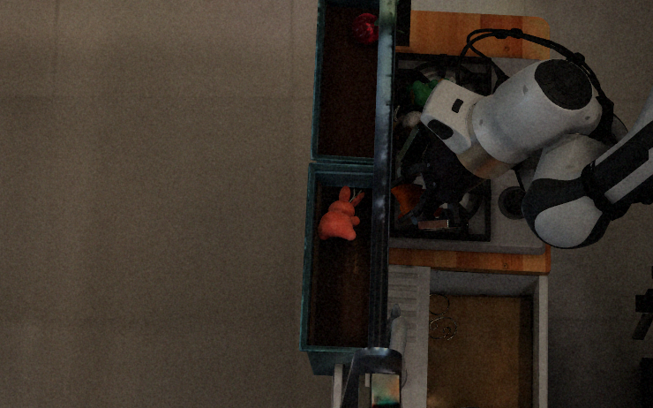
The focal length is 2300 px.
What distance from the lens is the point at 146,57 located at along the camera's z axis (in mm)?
3875

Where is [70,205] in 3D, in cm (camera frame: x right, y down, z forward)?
(-41.9, 0.2, 375.3)

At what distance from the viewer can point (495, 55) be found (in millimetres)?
3248

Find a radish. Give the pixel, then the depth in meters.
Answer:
(362,34), 3.061 meters

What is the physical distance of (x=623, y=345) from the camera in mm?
3683

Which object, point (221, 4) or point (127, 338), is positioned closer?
point (127, 338)

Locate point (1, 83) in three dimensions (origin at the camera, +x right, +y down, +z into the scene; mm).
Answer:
(-544, -202, 3844)

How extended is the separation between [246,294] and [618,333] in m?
0.600

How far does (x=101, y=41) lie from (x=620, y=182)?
1518mm

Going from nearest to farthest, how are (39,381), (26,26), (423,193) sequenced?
1. (423,193)
2. (39,381)
3. (26,26)

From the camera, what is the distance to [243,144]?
381.2 centimetres

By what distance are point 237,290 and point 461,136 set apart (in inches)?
41.78

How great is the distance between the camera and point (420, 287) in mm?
3090

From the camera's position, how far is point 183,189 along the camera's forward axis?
3773 mm

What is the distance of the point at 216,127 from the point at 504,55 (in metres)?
0.725

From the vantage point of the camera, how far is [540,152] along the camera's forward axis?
8.881ft

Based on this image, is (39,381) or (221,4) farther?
(221,4)

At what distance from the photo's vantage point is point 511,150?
8.817 feet
